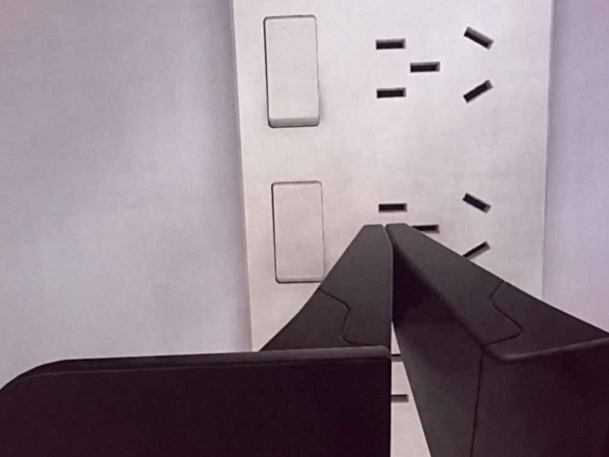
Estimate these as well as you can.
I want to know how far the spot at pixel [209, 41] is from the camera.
17.0 centimeters
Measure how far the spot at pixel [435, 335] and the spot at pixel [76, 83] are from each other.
14.9 centimeters
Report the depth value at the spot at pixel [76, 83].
17.3 centimeters
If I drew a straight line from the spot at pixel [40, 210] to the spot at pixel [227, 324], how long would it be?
7.4 centimeters
